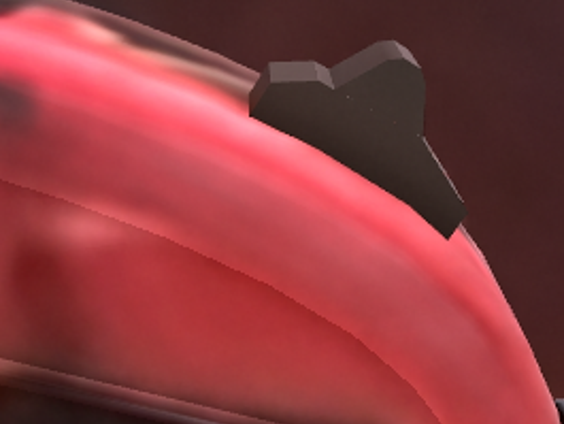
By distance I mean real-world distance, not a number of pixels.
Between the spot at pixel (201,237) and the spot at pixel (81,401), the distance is 1.4 cm.
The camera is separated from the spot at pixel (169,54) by 10.8 cm.
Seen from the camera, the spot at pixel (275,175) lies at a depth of 9.4 cm.
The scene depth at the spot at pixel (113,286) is 9.2 cm.
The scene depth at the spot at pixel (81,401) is 9.2 cm.
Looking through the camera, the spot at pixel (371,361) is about 9.4 cm away.
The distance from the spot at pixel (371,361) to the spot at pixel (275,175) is 1.5 cm.
